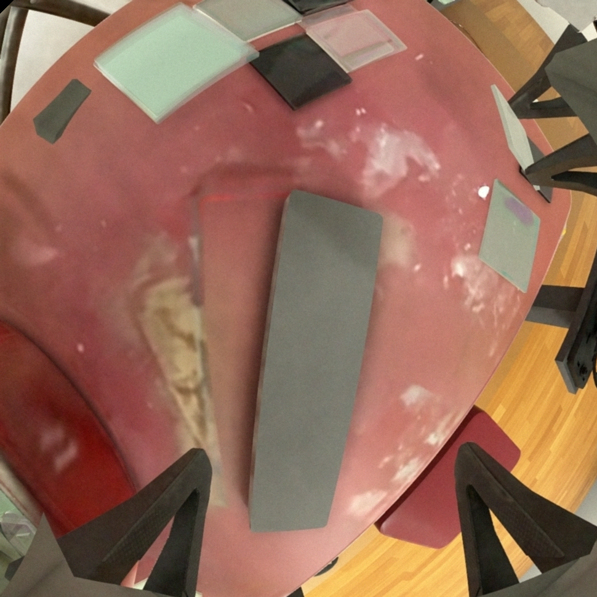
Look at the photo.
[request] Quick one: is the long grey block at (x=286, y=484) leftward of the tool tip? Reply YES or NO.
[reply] YES
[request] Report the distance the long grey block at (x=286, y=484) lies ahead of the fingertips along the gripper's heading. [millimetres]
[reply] Something like 33mm.
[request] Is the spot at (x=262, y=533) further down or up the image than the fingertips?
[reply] In the image, the spot at (x=262, y=533) appears further down.
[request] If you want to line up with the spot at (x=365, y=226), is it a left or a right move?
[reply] Right for the spot at (x=365, y=226).
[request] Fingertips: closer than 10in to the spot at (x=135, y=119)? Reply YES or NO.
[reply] YES
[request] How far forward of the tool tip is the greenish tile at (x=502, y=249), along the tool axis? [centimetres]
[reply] 14.6cm forward.
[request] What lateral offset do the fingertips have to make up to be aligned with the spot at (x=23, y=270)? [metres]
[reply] 0.190m to the left, more or less.
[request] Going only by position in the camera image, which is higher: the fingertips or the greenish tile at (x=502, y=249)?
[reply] The greenish tile at (x=502, y=249) is higher in the camera image.
